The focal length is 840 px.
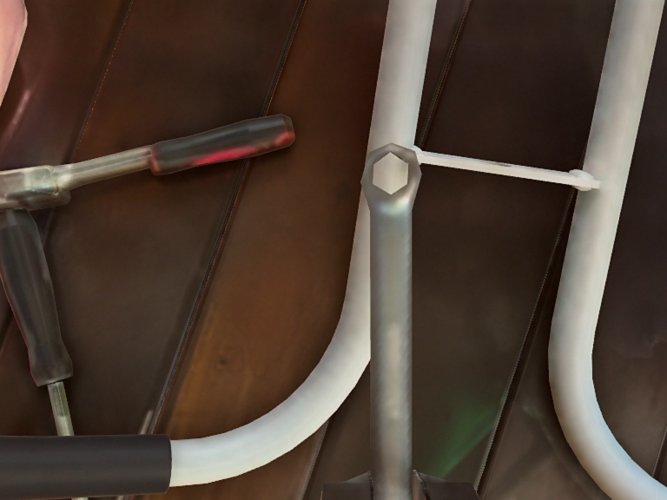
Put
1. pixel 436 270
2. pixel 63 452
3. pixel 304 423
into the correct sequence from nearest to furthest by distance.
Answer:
pixel 63 452
pixel 304 423
pixel 436 270

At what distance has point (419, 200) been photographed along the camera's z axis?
0.408 meters

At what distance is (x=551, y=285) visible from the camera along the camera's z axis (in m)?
0.406

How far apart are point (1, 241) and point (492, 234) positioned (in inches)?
8.97

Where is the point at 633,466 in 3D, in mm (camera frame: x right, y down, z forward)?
(139, 100, 382)

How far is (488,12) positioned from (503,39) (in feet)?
0.051

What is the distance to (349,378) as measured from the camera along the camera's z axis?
1.246 ft

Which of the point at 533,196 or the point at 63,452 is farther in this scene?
the point at 533,196

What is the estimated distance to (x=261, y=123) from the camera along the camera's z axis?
1.279 feet

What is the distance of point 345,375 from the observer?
379 millimetres

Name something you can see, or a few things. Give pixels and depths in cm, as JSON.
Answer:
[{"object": "black handled driver", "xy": [23, 249], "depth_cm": 37.9}, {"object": "ratchet", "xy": [277, 129], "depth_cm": 39.0}, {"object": "silver combination wrench", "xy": [393, 269], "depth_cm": 22.4}]

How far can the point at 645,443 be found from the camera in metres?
0.403

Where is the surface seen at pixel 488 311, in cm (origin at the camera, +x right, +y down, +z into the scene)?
(7.6, 3.0, 40.4)

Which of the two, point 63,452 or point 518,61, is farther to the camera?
point 518,61

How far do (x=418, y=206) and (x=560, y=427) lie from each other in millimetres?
128

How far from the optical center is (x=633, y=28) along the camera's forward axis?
350 mm

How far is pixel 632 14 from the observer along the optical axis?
13.76 inches

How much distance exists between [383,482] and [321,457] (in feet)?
0.575
